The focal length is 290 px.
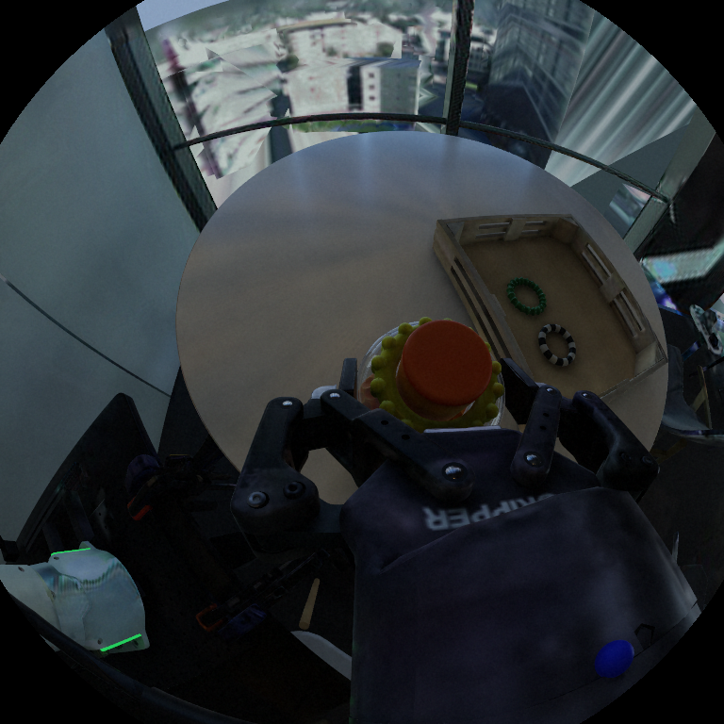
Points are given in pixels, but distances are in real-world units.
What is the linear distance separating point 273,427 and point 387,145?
0.722m

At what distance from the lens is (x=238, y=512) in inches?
2.43

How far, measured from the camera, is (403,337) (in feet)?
0.472

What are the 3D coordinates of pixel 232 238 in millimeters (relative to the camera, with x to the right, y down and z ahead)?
(-223, -213, 435)

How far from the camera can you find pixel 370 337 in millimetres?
345

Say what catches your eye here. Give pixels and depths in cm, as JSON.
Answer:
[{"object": "wooden tray", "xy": [489, 307], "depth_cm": 29.9}, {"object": "green ring", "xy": [514, 282], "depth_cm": 36.0}]

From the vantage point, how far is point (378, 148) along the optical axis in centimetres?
55.6

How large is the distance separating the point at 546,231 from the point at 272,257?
1.518 ft

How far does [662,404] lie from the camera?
11.21 inches

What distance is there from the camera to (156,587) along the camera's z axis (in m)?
0.247

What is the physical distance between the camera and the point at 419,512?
0.215 ft

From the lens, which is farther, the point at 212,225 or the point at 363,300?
the point at 212,225

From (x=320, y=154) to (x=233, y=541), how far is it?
3.036 ft

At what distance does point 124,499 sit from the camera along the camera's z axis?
0.986 ft

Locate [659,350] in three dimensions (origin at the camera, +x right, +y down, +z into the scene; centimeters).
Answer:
(43.6, -1.7, 26.6)

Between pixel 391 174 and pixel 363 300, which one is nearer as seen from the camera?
pixel 363 300

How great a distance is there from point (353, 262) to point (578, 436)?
1.166ft

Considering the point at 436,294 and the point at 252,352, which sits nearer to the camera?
the point at 252,352
